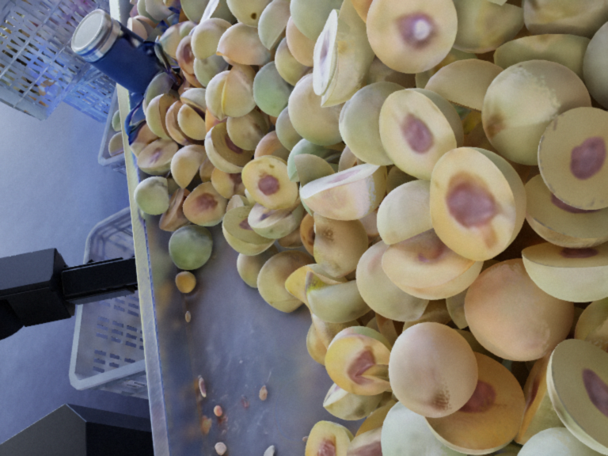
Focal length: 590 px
**In this picture, how far from the camera is the blue flask at pixel <133, 55> in m? Answer in a sentence.**
The depth of the blue flask at pixel <133, 55> is 0.939 m.

**Check whether the distance from the camera to the crate at pixel <135, 371> exceeds 2.3 m. Write 1 for yes and 0 for no.**
0

**the spot at pixel <241, 52> vs the green peach at pixel <191, 239>, which is further away
Answer in a sentence.**
Of the spot at pixel <241, 52> and the green peach at pixel <191, 239>, the one sitting further away is the green peach at pixel <191, 239>.

